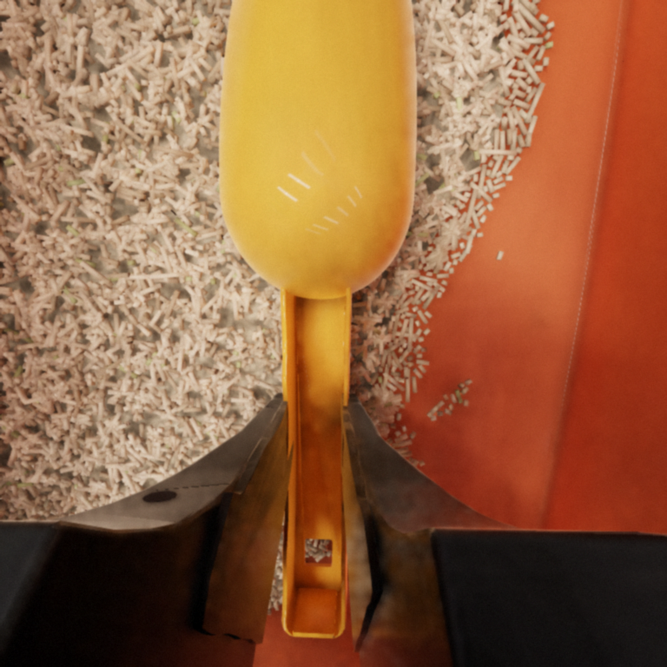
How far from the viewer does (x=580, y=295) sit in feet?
0.49

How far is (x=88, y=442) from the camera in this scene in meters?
0.15

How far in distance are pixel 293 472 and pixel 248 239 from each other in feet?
0.27

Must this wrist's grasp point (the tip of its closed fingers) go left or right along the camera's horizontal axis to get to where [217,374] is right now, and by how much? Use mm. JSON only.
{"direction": "left", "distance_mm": 36}

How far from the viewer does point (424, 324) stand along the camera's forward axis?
0.15 metres

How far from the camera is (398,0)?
0.11 metres

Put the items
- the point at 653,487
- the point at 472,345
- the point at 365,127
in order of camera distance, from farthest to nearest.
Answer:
the point at 472,345 → the point at 653,487 → the point at 365,127

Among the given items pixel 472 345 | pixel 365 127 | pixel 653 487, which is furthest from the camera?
pixel 472 345

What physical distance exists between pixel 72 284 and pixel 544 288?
0.545 feet

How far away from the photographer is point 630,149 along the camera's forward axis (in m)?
0.13

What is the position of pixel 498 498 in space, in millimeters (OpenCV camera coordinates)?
(68, 68, 167)

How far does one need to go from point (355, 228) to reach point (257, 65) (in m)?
0.05

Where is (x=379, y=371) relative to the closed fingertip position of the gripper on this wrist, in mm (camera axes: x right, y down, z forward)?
(23, -2, 20)

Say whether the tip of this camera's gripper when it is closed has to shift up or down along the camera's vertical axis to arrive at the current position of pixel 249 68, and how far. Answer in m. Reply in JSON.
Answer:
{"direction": "up", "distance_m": 0.081}

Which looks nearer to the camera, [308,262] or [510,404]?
[308,262]

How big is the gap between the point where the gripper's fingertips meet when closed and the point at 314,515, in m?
0.05

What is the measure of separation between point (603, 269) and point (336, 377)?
0.327 feet

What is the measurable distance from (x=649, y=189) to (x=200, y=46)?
0.14m

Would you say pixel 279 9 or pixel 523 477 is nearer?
pixel 279 9

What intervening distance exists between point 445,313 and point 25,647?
14.3cm

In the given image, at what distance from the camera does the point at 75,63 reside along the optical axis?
0.419 ft

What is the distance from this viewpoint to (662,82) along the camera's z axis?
0.390ft

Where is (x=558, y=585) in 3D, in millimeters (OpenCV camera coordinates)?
(15, 17, 27)

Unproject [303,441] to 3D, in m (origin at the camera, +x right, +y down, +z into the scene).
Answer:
(-0.011, 0.039, 0.146)

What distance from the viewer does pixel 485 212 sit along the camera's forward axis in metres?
0.14

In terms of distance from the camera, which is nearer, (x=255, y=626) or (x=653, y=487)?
(x=255, y=626)

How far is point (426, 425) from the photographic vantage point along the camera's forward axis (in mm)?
161
